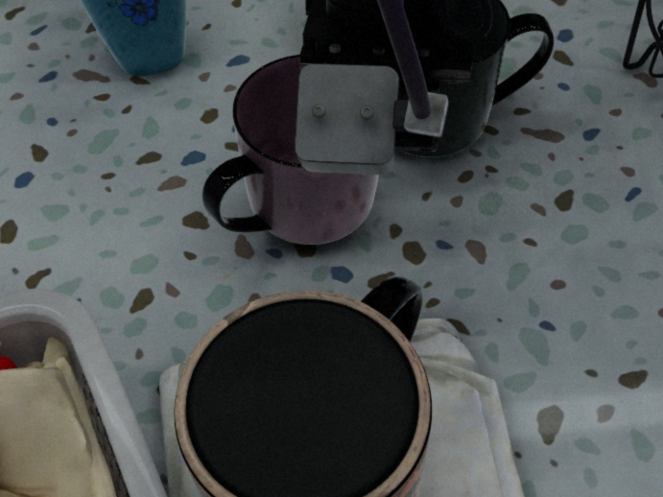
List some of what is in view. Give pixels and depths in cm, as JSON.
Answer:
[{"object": "dark patterned cup", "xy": [301, 439], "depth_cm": 32.0}]

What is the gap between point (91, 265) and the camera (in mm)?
543

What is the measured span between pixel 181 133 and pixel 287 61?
0.13 meters

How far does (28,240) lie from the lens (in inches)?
21.90

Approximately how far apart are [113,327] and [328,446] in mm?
241

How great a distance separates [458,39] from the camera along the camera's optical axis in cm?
38.9

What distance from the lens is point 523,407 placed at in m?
0.48

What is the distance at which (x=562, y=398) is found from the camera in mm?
481

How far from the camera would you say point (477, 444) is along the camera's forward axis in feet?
1.42

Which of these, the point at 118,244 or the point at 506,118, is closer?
the point at 118,244

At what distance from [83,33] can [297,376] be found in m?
0.45

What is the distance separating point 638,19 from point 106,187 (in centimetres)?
39.1

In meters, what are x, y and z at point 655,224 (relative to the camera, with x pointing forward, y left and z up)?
(0.550, -0.213, 0.016)

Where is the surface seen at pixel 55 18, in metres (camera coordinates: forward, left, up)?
(0.687, 0.228, 0.190)

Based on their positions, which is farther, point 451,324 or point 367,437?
point 451,324

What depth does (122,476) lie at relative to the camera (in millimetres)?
368

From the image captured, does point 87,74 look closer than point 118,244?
No

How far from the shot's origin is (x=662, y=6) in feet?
2.21
